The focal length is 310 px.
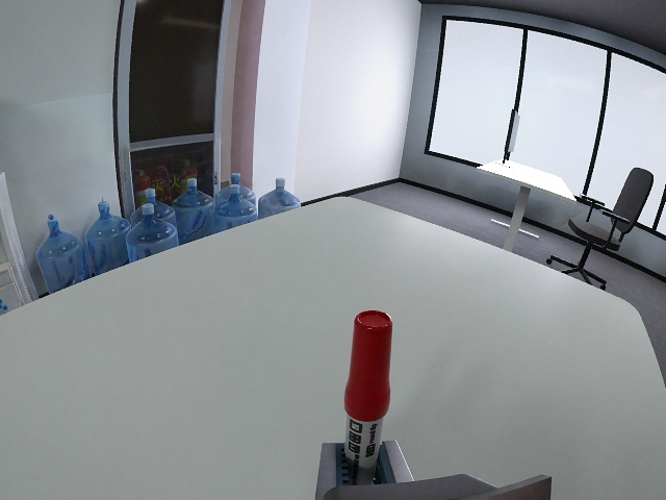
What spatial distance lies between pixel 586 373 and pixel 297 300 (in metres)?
0.351

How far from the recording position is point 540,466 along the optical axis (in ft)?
0.530

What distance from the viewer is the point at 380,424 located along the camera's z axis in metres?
0.086

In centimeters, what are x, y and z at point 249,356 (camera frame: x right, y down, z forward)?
(-7.4, 9.5, 25.7)

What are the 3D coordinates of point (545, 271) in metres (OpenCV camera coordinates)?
(0.391, 0.039, 0.475)

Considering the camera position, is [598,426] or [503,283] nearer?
[598,426]

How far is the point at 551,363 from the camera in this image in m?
0.268

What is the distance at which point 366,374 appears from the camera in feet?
0.254

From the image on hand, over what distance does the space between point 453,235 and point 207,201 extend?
5.072 ft

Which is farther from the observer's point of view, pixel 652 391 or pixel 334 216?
pixel 334 216

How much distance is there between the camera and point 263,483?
15.5 cm

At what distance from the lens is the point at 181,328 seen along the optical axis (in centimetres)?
27.4

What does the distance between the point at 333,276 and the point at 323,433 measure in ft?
0.732

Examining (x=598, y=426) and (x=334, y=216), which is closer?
(x=598, y=426)

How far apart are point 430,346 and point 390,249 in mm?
219

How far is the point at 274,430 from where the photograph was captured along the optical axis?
0.194 meters

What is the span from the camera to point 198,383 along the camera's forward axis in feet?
0.722
